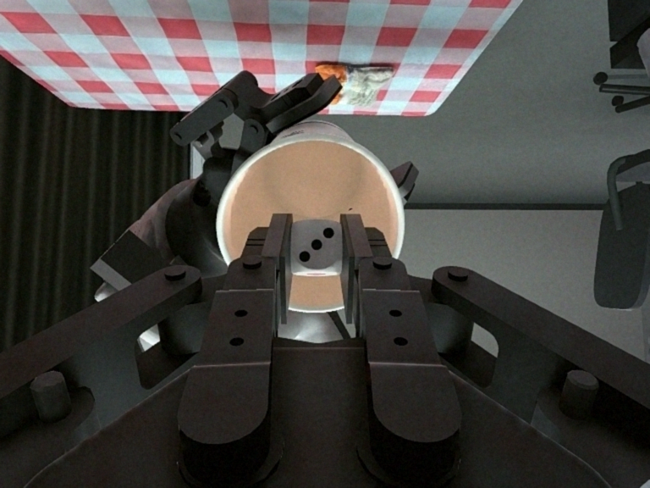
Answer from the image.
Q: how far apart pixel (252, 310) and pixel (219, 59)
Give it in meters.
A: around 0.558 metres
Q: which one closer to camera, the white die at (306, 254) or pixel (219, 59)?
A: the white die at (306, 254)
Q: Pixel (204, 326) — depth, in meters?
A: around 0.112 metres
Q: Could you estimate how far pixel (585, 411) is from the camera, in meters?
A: around 0.079 metres
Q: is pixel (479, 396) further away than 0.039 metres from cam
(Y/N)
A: Y
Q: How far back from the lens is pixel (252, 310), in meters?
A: around 0.088 metres
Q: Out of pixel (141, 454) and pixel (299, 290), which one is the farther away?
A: pixel (299, 290)
